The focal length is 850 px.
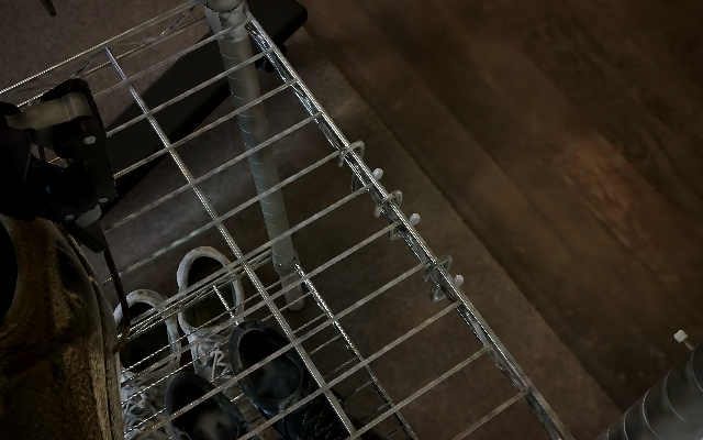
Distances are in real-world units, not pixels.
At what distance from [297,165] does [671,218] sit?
0.514m

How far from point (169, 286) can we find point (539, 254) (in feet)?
1.602

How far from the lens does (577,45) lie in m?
1.276

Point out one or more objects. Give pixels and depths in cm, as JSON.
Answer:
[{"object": "wire shoe rack", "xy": [223, 15], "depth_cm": 57.1}]

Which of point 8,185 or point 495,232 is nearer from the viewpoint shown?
point 8,185

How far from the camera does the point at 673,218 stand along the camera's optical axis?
114.9cm

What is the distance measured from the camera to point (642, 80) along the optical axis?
4.089 feet

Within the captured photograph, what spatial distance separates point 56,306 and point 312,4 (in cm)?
98.8

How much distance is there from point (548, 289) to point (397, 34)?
454 mm

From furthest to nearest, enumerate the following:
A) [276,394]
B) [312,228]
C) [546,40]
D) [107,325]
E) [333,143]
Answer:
[546,40]
[312,228]
[276,394]
[333,143]
[107,325]

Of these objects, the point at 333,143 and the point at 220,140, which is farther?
the point at 220,140

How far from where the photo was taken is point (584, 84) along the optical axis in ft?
4.086

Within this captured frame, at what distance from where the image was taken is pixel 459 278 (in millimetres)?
539

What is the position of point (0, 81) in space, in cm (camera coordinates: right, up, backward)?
(-51.7, 20.3, -125.7)

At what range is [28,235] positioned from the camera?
0.414m

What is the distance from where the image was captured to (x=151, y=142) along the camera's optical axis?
42.00 inches

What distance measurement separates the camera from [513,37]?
1.284 metres

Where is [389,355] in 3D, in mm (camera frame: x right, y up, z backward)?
(47, -169, -1065)
